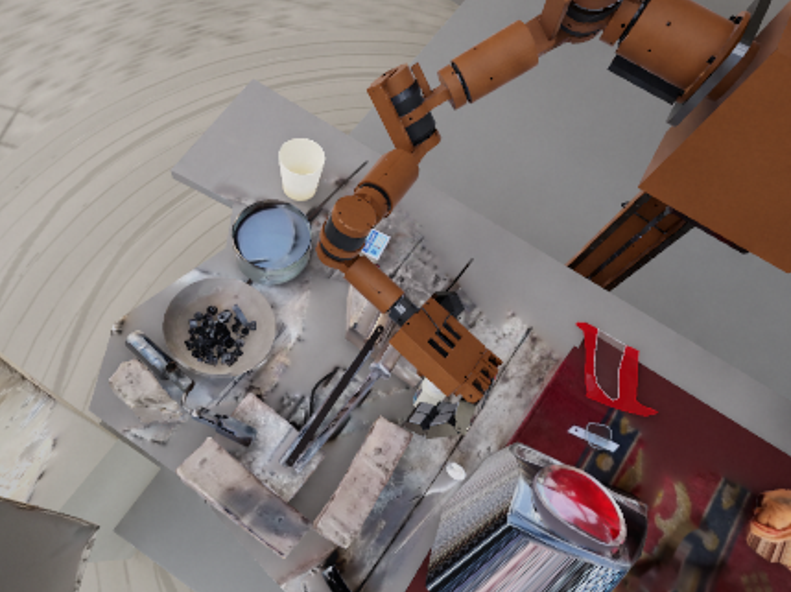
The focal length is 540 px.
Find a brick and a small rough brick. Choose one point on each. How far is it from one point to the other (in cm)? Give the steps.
Brick: at (384, 436), depth ≈ 92.5 cm
Small rough brick: at (153, 404), depth ≈ 89.3 cm
Offset across the image ≈ 38.7 cm
Depth offset = 92.5 - 89.3 = 3.2 cm
Distance = √(offset across the image² + depth offset²) = √(38.7² + 3.2²) = 38.8 cm
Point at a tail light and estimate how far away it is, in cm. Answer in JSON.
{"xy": [543, 532], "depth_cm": 84.2}
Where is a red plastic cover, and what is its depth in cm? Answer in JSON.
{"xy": [605, 378], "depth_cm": 112.4}
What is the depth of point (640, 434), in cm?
110.0
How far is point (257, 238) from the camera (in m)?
1.107
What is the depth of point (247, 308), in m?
1.085
